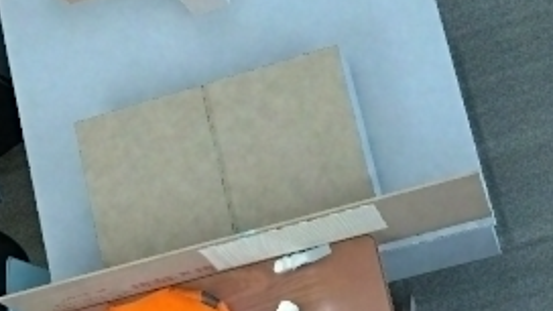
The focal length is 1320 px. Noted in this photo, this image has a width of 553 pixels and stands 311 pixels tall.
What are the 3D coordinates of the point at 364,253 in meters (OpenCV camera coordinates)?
(0.152, 0.168, 2.296)

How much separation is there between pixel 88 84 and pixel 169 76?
16.6 centimetres

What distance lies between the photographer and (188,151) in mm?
2372

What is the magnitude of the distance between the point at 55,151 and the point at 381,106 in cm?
63.9

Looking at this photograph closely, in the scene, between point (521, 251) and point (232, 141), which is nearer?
point (232, 141)

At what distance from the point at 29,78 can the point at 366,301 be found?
83.5 centimetres

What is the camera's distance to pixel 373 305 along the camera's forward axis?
7.462ft

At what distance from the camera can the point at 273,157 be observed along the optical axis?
2.337 m

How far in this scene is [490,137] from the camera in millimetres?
3060

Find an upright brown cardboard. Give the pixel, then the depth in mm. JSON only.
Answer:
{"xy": [123, 279], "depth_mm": 2275}

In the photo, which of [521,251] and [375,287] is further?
[521,251]

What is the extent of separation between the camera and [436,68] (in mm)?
2451

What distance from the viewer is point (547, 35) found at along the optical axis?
3.080 meters

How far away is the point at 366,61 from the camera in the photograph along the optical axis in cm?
248.0

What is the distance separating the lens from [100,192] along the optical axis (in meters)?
2.391

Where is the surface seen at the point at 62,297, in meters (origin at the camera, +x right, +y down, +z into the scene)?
(-0.377, 0.250, 2.305)

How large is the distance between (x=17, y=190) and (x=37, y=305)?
99.6 cm
